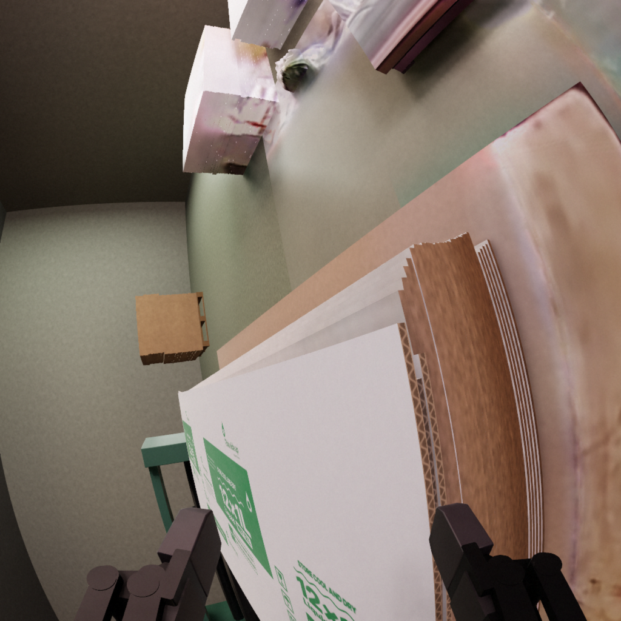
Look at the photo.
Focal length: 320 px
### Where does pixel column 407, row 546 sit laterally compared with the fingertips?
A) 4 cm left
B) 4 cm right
B

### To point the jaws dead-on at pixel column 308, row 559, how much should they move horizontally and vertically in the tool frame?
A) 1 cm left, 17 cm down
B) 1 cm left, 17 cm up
A

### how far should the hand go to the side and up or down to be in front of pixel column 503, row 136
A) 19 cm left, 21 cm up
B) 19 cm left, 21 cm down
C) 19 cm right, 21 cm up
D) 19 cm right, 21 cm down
C

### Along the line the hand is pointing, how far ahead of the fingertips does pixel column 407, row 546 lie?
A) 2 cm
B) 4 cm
B

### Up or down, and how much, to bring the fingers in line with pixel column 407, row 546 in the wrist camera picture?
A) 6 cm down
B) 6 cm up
A

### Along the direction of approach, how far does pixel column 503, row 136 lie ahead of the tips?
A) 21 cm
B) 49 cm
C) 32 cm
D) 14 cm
A

